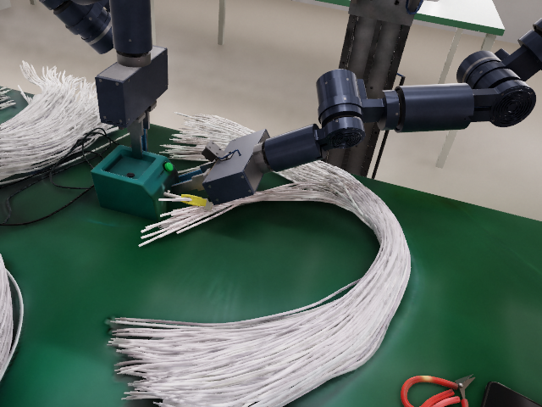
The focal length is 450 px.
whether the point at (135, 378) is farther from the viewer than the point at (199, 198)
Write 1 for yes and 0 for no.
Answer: 0
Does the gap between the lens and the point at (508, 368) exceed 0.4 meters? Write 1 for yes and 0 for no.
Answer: 1
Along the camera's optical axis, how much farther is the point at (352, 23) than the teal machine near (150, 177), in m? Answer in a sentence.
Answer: Along the optical axis, the point at (352, 23) lies beyond the teal machine near (150, 177) by 0.289 meters.
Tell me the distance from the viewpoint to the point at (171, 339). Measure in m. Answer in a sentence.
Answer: The scene depth at the point at (171, 339) is 0.588 meters.
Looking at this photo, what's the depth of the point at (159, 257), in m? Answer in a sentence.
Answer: Relative to the camera, the point at (159, 257) sits at a depth of 0.702 meters.
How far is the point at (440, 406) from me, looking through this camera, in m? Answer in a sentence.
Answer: From the viewpoint of this photo, the point at (440, 406) is 0.551 meters away.
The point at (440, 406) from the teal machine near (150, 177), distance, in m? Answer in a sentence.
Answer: The actual distance between the point at (440, 406) and the teal machine near (150, 177) is close to 0.536 meters.
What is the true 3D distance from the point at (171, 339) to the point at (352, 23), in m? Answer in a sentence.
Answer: The Euclidean distance from the point at (171, 339) to the point at (352, 23) measures 0.806 meters.
